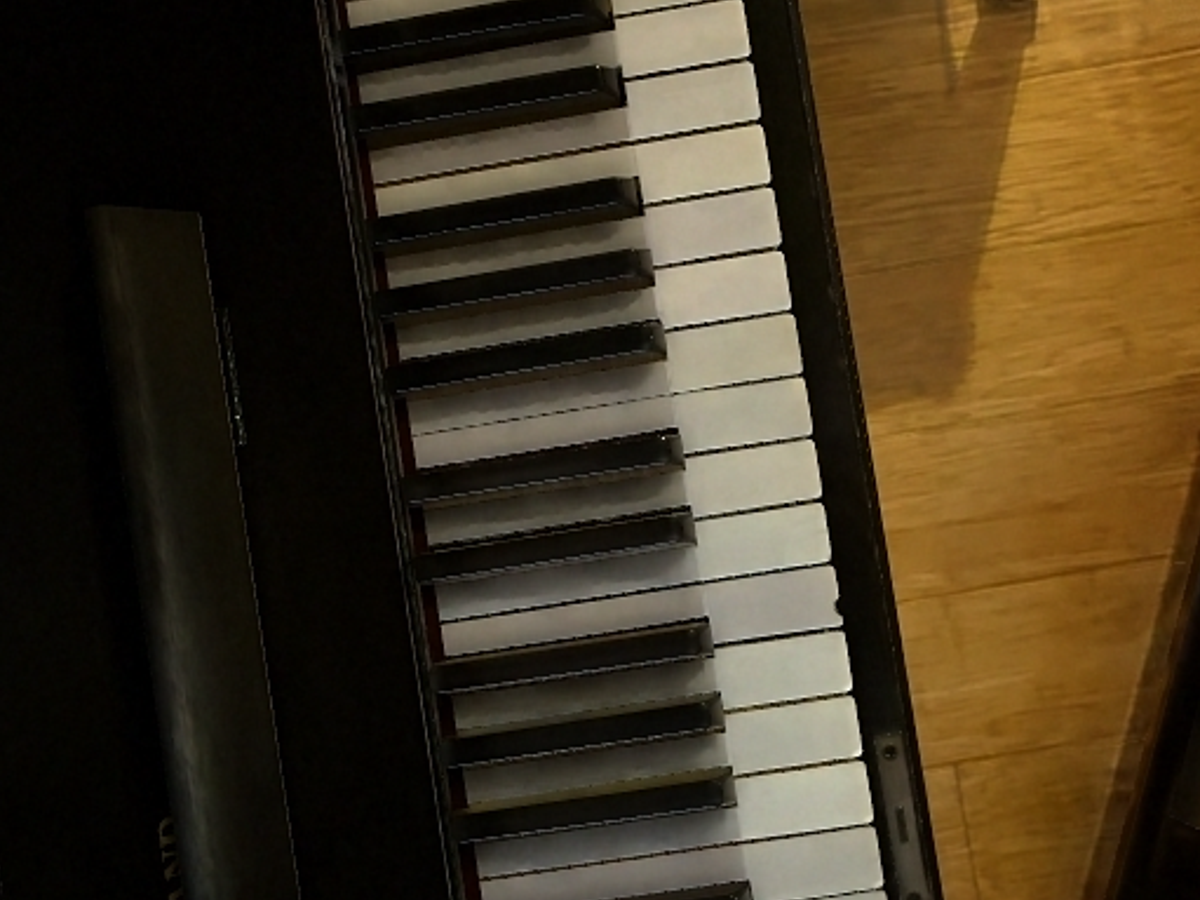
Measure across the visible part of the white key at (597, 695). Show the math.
Real size: about 14.5 cm
Endpoints: (453, 716), (847, 660)
Apparent size = sqrt((847 - 453)^2 + (716 - 660)^2) = 398 px
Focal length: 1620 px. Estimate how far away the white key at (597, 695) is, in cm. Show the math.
Distance from the camera = focal length * real size / apparent size = 1620 * 14.5 / 398 = 59.0 cm
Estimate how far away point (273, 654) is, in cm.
48.9
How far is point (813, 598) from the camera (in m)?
0.59
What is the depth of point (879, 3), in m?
1.36
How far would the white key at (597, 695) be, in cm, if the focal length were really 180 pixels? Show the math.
Distance from the camera = focal length * real size / apparent size = 180 * 14.5 / 398 = 6.6 cm
